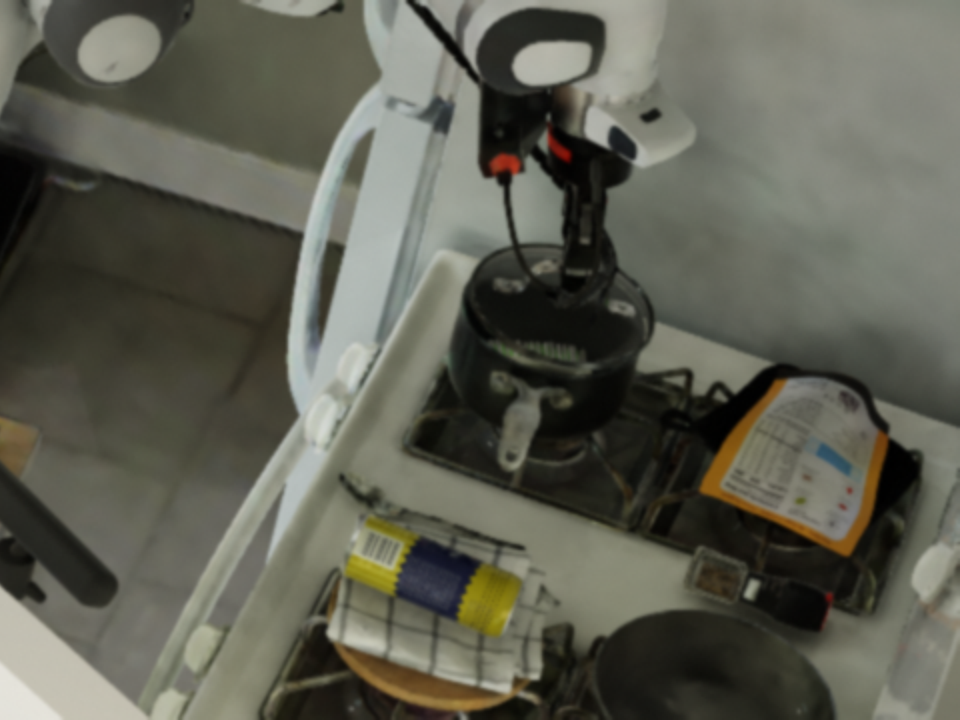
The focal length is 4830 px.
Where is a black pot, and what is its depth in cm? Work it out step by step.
Pixel: (591, 409)
Edges: (448, 358), (603, 426)
Size in the image = sqrt((603 - 448)**2 + (426 - 358)**2) = 169 px
Physical size ~ 14.9 cm
Distance = focal length * physical size / size in the image = 4830 * 14.9 / 169 = 425.8 cm
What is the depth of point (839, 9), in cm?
422.6
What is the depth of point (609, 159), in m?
4.085
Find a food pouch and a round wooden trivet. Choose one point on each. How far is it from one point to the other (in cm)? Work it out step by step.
Food pouch: pixel (801, 449), depth ~ 422.9 cm
Round wooden trivet: pixel (447, 695), depth ~ 393.6 cm
Difference in the image plane ~ 37.3 cm
Depth difference = 422.9 - 393.6 = 29.3 cm
Total distance = sqrt(difference in the image plane**2 + depth difference**2) = sqrt(37.3**2 + 29.3**2) = 47.4 cm
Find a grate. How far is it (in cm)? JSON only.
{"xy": [657, 435], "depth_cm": 427.6}
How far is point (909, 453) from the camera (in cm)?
430.1
